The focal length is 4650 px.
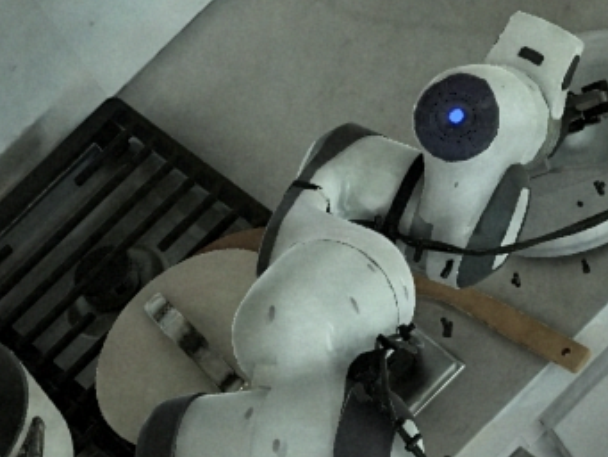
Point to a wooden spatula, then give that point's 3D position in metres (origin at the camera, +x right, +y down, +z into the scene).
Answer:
(498, 316), at (0.165, 0.075, 3.949)

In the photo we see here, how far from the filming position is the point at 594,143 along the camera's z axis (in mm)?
4008

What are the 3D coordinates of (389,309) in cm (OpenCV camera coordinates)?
(6.4, 6.1, 348.2)

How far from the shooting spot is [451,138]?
3.662 meters

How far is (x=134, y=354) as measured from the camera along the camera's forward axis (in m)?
4.028

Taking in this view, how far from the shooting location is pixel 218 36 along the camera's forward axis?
432.7cm

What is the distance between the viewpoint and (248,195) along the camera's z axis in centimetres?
410.7

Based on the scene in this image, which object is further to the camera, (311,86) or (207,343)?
(311,86)

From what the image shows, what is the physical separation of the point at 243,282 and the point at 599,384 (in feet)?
1.050

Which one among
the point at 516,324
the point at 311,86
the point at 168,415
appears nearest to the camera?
the point at 168,415

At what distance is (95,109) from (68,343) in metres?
0.265

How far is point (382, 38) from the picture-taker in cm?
422.9

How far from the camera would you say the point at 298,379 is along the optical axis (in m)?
3.410

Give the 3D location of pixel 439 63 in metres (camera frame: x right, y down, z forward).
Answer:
(0.122, -0.148, 4.177)

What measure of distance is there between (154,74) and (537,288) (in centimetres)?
54.2

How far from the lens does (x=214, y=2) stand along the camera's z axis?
4358 mm

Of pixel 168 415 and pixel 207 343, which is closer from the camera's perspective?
pixel 168 415
